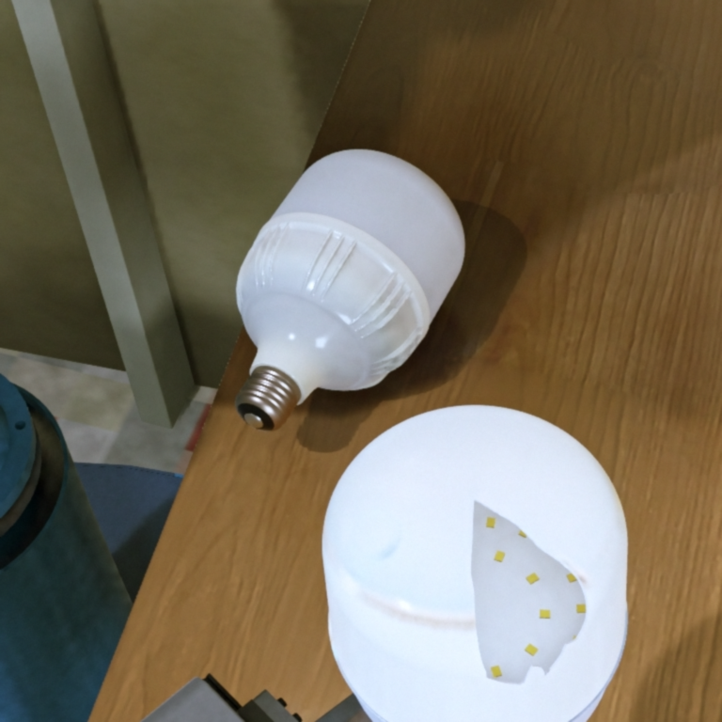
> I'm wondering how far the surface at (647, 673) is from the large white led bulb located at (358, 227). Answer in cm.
around 24.6 cm
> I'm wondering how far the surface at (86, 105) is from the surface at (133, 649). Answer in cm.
around 75.9 cm
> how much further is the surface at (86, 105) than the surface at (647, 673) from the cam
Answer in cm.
around 69.1 cm
